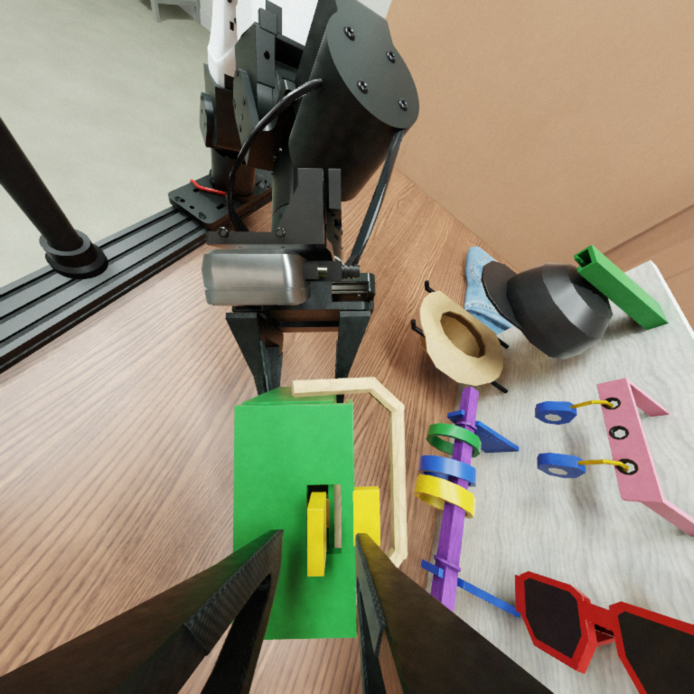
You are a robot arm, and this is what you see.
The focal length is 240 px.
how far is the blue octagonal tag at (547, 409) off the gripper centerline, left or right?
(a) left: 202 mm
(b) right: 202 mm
b
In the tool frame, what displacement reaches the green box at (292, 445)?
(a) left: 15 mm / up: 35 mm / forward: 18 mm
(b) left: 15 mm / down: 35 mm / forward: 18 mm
a
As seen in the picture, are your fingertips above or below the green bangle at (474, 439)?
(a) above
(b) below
b
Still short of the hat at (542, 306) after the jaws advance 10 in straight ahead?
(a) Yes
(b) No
b
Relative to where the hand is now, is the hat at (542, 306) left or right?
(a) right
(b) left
a
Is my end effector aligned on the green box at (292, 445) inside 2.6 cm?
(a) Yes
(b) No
b
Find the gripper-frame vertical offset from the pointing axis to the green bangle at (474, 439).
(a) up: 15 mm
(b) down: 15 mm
b
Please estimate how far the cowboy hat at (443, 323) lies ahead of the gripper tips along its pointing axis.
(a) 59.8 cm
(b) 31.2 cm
b
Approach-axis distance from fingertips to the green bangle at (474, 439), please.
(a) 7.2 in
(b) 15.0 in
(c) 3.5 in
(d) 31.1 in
a
